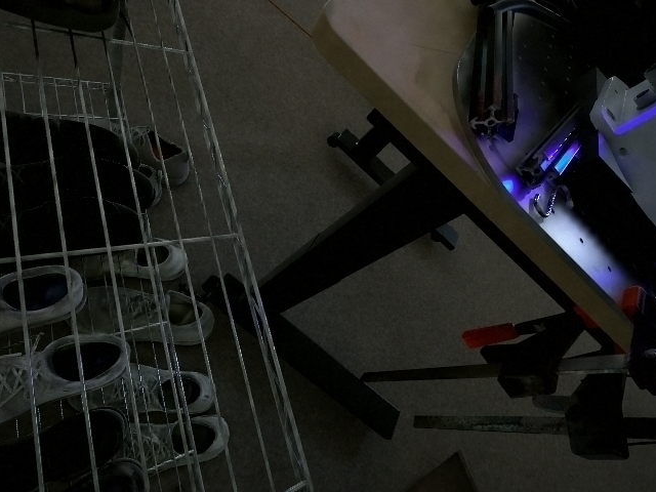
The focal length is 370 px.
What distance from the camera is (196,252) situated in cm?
94.5

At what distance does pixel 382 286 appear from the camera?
4.090 ft

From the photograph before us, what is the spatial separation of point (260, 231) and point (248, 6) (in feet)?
3.24

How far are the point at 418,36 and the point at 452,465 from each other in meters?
1.20

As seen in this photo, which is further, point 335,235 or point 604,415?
point 335,235

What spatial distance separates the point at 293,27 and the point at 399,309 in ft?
4.07

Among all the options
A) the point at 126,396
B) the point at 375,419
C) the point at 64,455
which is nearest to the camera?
the point at 64,455

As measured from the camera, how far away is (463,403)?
123.7 centimetres

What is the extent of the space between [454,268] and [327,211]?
0.60 m

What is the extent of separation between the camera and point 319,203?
123.9 centimetres

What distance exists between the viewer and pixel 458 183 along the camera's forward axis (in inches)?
12.47

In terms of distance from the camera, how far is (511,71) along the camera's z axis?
33.9 centimetres

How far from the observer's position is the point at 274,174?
1184 mm

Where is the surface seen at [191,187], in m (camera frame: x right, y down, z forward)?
(-0.385, -0.166, 1.009)

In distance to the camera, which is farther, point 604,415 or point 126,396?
point 126,396

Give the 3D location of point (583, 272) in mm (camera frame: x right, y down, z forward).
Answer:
(217, 22, 323)

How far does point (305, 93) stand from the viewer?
142.2 cm

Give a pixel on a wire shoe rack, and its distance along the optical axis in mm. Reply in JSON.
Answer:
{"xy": [119, 32], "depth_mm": 706}
